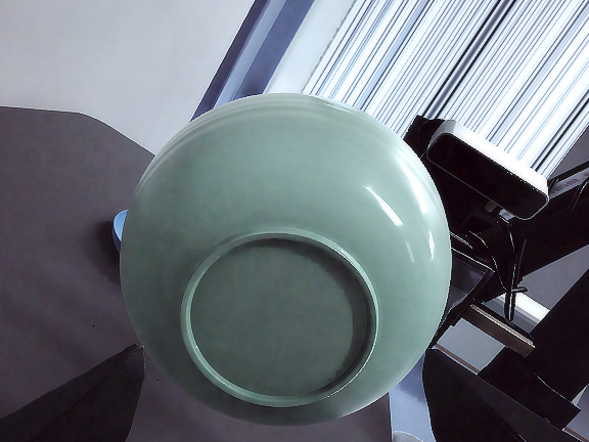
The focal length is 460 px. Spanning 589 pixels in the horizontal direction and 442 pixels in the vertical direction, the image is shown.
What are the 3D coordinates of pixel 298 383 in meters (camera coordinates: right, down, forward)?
(0.001, 0.053, 0.151)

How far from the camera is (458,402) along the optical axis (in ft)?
0.332

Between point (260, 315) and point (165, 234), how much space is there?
0.128 feet

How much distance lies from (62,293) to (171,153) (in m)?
0.353

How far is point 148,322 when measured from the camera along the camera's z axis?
154mm

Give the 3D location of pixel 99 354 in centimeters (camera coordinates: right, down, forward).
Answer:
(-17.0, 11.6, 40.2)

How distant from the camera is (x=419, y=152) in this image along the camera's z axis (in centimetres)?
33.1

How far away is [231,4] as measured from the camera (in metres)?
1.394

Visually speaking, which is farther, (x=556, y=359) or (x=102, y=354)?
(x=556, y=359)

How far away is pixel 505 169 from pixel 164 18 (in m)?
1.038

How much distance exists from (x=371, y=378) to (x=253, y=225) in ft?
0.216

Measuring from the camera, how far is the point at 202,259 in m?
0.138

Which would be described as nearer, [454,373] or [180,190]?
[454,373]

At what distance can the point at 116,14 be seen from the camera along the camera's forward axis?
0.923m

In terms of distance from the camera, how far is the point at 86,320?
430mm

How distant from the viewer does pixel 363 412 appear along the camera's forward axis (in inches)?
22.09

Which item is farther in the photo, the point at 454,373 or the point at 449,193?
the point at 449,193
